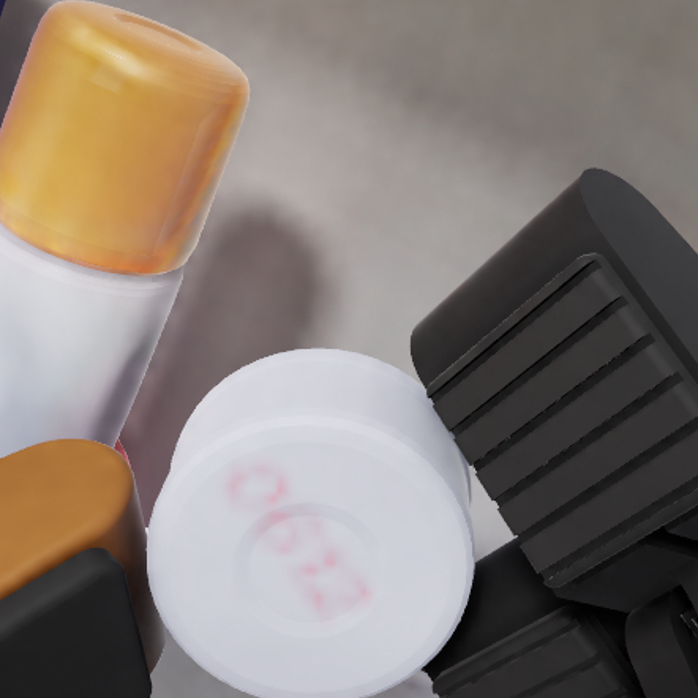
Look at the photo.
The actual distance between the spot at <296, 461> and the spot at <109, 240> is close to 3.4 inches.
The range from the camera to the spot at <109, 240> is 6.6 inches.
The camera sees the spot at <215, 400> at a depth of 4.1 inches.
Seen from the camera, the spot at <299, 566> lies at a depth of 3.8 inches.
